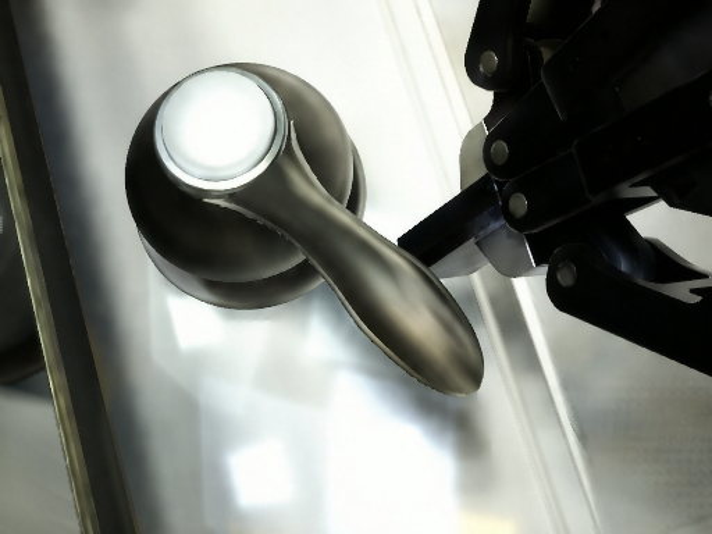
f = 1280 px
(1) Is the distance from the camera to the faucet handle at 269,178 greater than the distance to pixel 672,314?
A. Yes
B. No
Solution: A.
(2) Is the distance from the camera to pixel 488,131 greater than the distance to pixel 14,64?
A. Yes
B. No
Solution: B.
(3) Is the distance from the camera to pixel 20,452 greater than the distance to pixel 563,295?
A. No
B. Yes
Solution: A.
